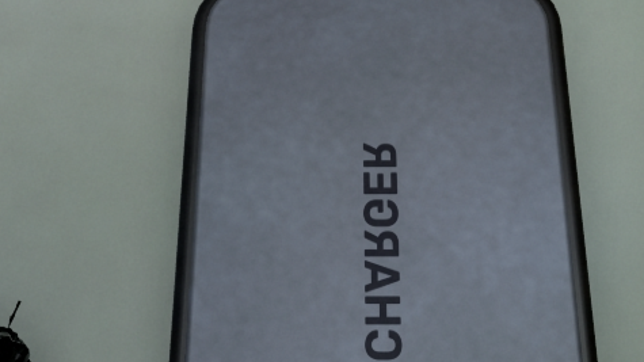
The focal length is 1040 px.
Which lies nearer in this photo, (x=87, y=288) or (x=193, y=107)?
(x=193, y=107)

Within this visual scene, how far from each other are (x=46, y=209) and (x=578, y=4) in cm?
7.9

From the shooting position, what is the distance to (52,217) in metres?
0.14

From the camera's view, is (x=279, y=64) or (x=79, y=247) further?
(x=79, y=247)

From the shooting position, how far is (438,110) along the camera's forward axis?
107 mm

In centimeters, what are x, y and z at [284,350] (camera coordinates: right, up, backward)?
(-0.4, -1.6, -9.6)

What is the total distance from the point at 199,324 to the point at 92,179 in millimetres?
47

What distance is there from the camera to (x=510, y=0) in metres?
0.11

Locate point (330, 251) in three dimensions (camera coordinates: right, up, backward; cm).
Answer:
(0.1, -0.7, -10.0)

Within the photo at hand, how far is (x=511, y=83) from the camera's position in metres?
0.11

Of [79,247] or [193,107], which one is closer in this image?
[193,107]

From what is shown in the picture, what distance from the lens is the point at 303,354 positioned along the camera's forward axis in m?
0.10

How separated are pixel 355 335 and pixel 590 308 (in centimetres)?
2.2

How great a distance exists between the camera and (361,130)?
0.11m

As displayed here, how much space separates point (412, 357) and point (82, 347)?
0.05m

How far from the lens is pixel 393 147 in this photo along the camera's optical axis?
105 millimetres

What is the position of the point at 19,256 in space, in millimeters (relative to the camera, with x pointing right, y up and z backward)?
(-39, -10, -133)

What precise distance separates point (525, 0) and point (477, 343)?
3.9 cm

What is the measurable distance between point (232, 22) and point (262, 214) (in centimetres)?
2.3

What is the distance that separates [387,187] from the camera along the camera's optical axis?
0.338ft

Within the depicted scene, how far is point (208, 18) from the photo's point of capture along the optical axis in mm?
112
